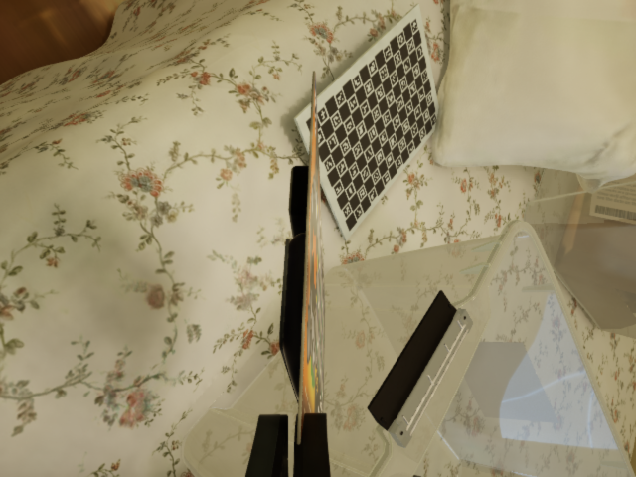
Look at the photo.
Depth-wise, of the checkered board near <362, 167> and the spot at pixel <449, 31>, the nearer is the checkered board near <362, 167>.
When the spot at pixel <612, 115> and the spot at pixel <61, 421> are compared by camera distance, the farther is the spot at pixel <612, 115>.
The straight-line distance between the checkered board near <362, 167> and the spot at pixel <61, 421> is 46.1cm.
